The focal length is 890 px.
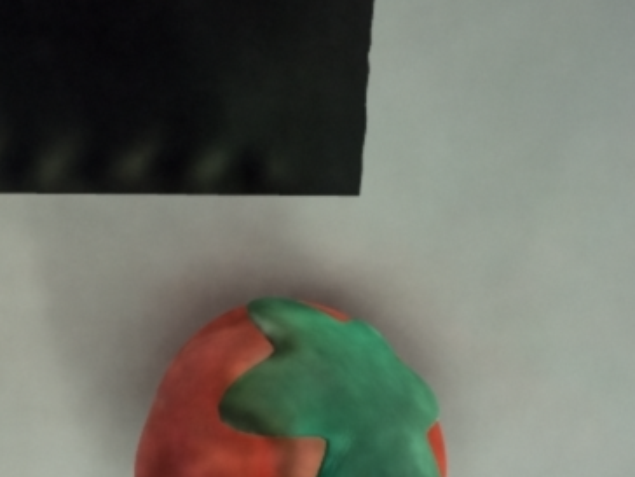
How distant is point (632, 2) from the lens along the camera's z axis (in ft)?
0.45

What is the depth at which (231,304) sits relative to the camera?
0.16 m

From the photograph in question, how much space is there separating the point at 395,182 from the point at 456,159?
0.01 m

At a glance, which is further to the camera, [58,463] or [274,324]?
[58,463]

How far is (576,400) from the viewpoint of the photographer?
7.06 inches

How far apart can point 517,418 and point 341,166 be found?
0.225 ft

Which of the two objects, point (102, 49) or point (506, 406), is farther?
point (506, 406)

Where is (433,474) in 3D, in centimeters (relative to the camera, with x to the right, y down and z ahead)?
(1.9, 3.8, 14.1)

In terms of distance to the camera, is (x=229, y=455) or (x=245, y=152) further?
(x=245, y=152)

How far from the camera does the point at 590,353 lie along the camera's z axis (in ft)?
0.57

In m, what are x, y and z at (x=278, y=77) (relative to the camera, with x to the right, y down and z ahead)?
(-0.006, -0.025, 0.140)

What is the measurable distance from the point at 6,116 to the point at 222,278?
46 mm

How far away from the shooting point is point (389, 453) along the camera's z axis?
133mm

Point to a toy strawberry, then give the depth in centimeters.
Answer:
(292, 416), 12.1 centimeters

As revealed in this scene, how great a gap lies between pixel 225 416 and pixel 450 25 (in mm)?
67

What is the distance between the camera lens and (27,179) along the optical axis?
0.478 feet

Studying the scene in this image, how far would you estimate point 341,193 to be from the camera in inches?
5.95

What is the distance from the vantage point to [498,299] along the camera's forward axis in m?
0.17
